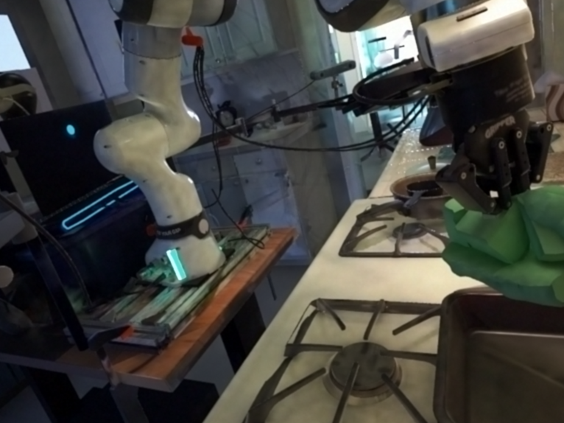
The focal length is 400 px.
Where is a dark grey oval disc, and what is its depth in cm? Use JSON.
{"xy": [3, 309], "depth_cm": 93.8}
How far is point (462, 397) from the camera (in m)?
0.389
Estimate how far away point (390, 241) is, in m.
0.829
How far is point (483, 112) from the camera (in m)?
0.332
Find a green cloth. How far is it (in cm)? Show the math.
Location: (520, 255)
Endpoints: (536, 303), (559, 185)
Size in the image = sqrt((559 - 536)^2 + (303 - 185)^2) = 120 px
Physical size: about 10.4 cm
Depth = focal length * physical size / size in the image = 400 * 10.4 / 120 = 34.7 cm
